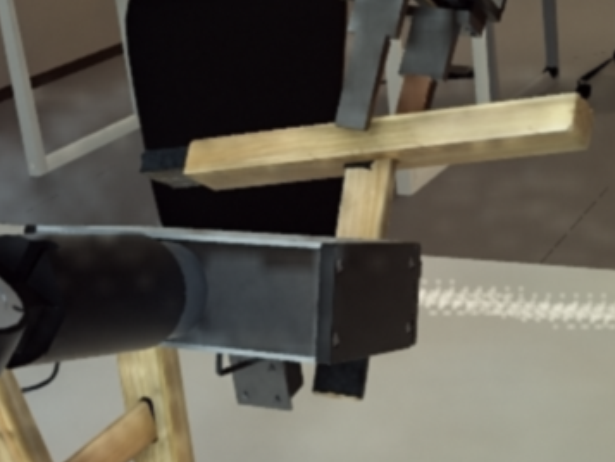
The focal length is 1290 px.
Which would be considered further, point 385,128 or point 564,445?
point 564,445

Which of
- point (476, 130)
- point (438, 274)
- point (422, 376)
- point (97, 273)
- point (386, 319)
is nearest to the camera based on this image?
point (97, 273)

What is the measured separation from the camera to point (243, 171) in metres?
0.677

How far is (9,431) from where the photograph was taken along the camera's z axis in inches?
26.31

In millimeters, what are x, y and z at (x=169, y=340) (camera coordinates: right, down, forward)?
(-53, 42, 494)

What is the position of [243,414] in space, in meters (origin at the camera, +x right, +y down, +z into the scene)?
(-0.053, 0.153, 1.074)

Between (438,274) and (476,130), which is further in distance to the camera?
(438,274)

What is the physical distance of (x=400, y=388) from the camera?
3.565 feet

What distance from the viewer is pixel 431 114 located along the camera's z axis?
630 millimetres

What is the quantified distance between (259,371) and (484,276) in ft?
2.511

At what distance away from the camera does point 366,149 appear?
2.106 ft

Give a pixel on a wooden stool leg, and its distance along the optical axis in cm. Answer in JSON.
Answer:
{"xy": [553, 124], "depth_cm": 60.2}

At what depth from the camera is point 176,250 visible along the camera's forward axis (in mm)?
482

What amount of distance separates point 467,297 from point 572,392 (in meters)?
0.227

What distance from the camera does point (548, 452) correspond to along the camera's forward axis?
3.152 ft

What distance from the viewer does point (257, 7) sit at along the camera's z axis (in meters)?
2.131

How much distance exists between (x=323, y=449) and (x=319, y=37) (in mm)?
1244

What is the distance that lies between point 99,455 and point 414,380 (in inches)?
16.22
